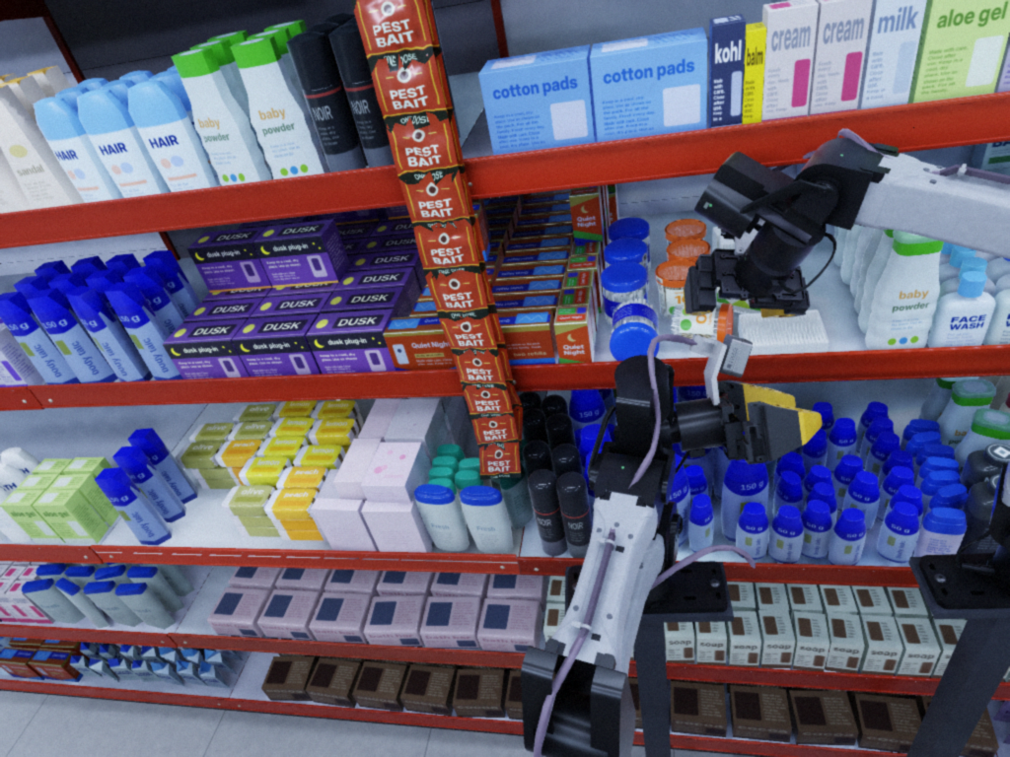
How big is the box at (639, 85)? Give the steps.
Real size ≈ 12.2 cm
Edges: (593, 91), (707, 77)
Size in pixels = √((707 - 593)² + (91 - 77)²) = 115 px
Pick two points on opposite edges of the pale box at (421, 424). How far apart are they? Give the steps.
Real size ≈ 8.8 cm
Edges: (394, 414), (438, 430)
Size in pixels = √((438 - 394)² + (430 - 414)²) = 47 px
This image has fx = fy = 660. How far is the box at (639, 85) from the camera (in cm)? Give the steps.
Depth = focal length · real size / size in pixels = 660 · 12.2 / 115 = 70.0 cm
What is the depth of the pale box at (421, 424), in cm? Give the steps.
Depth = focal length · real size / size in pixels = 660 · 8.8 / 47 = 123.6 cm
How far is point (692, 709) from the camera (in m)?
1.428
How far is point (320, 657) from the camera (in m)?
1.685
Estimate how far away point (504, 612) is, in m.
1.351
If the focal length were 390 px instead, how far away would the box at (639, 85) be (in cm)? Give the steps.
Depth = focal length · real size / size in pixels = 390 · 12.2 / 115 = 41.4 cm
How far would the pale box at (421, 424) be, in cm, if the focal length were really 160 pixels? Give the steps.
Depth = focal length · real size / size in pixels = 160 · 8.8 / 47 = 30.0 cm
